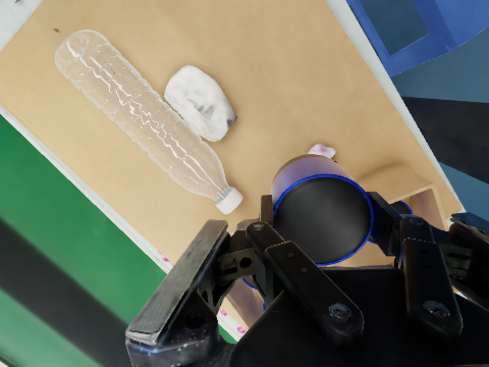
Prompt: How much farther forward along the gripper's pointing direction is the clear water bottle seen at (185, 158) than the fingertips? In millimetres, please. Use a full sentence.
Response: The axial distance from the jaws to the clear water bottle seen at (185, 158) is 119 mm.

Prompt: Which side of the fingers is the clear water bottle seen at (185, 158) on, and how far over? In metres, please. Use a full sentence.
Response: The left/right displacement of the clear water bottle seen at (185, 158) relative to the tool tip is 0.12 m left.

